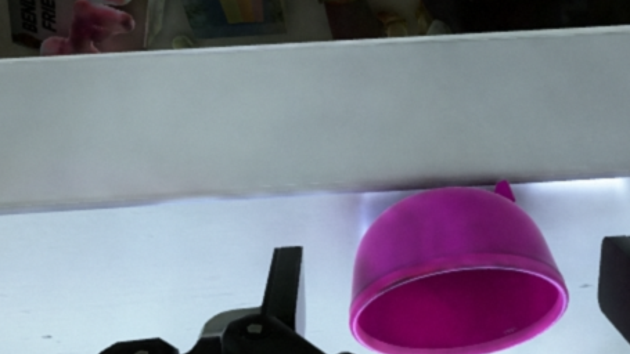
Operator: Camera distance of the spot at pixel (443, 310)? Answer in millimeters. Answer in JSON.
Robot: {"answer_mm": 189}
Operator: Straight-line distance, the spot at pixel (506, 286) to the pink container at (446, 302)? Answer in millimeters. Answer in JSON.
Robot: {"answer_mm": 20}
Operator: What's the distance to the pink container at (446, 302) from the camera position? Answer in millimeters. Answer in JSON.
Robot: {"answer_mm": 190}
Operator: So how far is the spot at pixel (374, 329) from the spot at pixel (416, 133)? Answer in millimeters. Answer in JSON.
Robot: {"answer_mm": 59}
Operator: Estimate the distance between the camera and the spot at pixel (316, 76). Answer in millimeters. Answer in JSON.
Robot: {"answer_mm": 200}
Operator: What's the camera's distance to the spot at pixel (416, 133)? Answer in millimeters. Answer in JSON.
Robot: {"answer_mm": 181}
